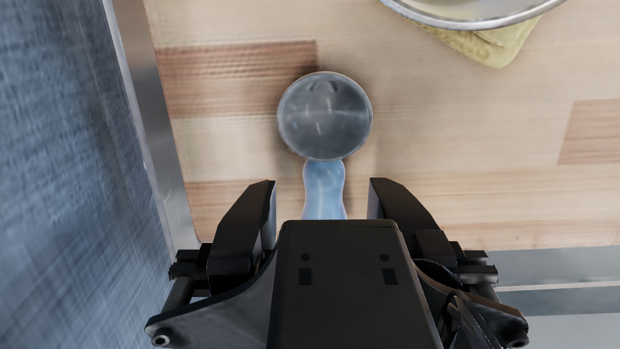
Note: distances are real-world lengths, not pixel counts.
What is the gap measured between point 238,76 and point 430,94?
80 mm

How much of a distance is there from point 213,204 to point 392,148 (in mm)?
88

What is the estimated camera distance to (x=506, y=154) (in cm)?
17.1

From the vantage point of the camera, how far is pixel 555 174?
6.90 inches

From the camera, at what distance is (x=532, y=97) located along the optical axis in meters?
0.159

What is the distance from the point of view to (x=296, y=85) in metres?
0.137

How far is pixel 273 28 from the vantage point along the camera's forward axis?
14.7 centimetres

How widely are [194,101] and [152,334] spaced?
9.4 centimetres

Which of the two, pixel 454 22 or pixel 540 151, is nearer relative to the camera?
pixel 454 22

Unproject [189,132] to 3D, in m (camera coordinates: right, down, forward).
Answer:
(-0.053, -0.018, 0.166)

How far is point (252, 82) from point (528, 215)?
146 millimetres

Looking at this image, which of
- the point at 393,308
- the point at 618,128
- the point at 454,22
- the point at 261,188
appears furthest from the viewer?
the point at 618,128

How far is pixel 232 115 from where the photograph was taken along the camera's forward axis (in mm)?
163

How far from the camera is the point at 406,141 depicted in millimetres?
168

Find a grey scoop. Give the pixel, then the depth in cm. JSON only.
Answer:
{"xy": [341, 117], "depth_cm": 15.8}

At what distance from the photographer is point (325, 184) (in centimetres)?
15.5

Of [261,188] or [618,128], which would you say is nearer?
[261,188]

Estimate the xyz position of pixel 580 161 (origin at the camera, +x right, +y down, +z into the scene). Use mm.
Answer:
(123, -6, 172)
